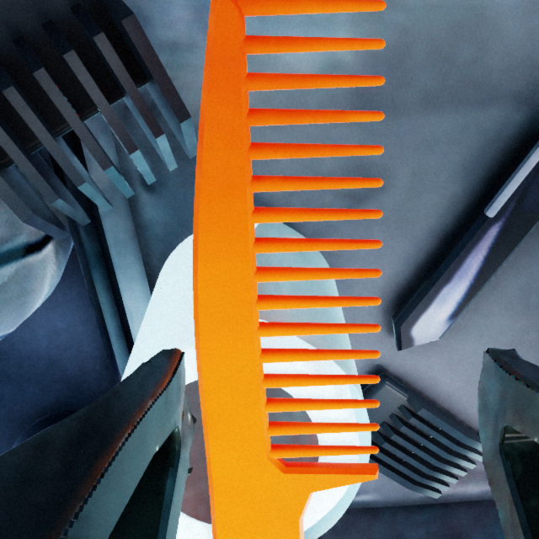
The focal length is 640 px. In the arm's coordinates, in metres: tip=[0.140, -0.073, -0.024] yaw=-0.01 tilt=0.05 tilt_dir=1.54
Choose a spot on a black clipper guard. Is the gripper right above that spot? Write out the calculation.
Black clipper guard: at (50, 66)
Going straight down, the gripper lands at: (320, 302)
Error right in the picture ≈ -0.060 m
Error up in the picture ≈ 0.046 m
Picture right, in the arm's axes = (cos(yaw), sin(yaw)) = (cos(-0.01), sin(-0.01)) = (1.000, -0.010)
Picture up, in the arm's axes = (-sin(yaw), cos(yaw)) = (0.010, 1.000)
Move = error right × picture right + error up × picture up = -0.060 × (1.000, -0.010) + 0.046 × (0.010, 1.000) = (-0.060, 0.047) m
Target = tip + move = (0.140, -0.073) + (-0.060, 0.047) = (0.080, -0.026) m
Distance to move = √((-0.060)² + 0.047²) = 0.076 m
Lined up (within 0.02 m)? 0.076 ≥ 0.02, so no
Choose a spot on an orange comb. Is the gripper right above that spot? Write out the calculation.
Orange comb: at (226, 284)
Going straight down, the gripper lands at: (320, 302)
Error right in the picture ≈ -0.020 m
Error up in the picture ≈ 0.005 m
Picture right, in the arm's axes = (cos(yaw), sin(yaw)) = (cos(-0.01), sin(-0.01)) = (1.000, -0.010)
Picture up, in the arm's axes = (-sin(yaw), cos(yaw)) = (0.010, 1.000)
Move = error right × picture right + error up × picture up = -0.020 × (1.000, -0.010) + 0.005 × (0.010, 1.000) = (-0.020, 0.005) m
Target = tip + move = (0.140, -0.073) + (-0.020, 0.005) = (0.120, -0.068) m
Distance to move = √((-0.020)² + 0.005²) = 0.021 m
Lined up (within 0.02 m)? 0.021 ≥ 0.02, so no
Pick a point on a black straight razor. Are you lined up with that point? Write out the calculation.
Black straight razor: at (456, 268)
Going straight down, the gripper lands at: (320, 302)
Error right in the picture ≈ 0.053 m
Error up in the picture ≈ -0.026 m, ignoring height (the point only appears above the landing spot because of the viewpoint)
Picture right, in the arm's axes = (cos(yaw), sin(yaw)) = (cos(-0.01), sin(-0.01)) = (1.000, -0.010)
Picture up, in the arm's axes = (-sin(yaw), cos(yaw)) = (0.010, 1.000)
Move = error right × picture right + error up × picture up = 0.053 × (1.000, -0.010) + (-0.026) × (0.010, 1.000) = (0.053, -0.027) m
Target = tip + move = (0.140, -0.073) + (0.053, -0.027) = (0.193, -0.100) m
Distance to move = √(0.053² + (-0.027)²) = 0.059 m
Lined up (within 0.02 m)? 0.059 ≥ 0.02, so no
